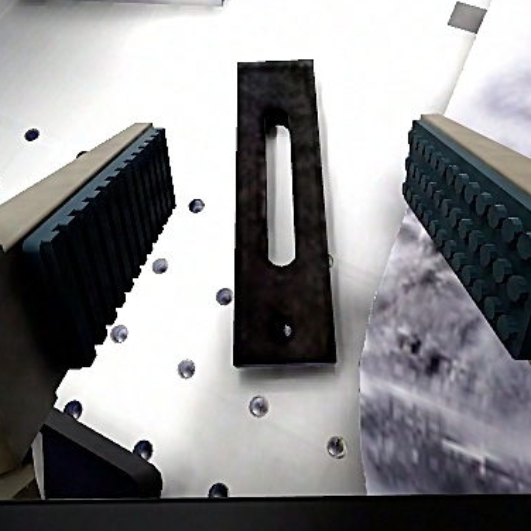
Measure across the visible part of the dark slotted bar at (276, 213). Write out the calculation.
Actual size ~ 3.0 cm
Opposite edges: (234, 214), (324, 212)
Size in pixels = sqrt((324 - 234)**2 + (214 - 212)**2) = 90 px
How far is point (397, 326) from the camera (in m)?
0.133
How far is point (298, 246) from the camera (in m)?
0.137
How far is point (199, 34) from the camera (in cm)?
18.9
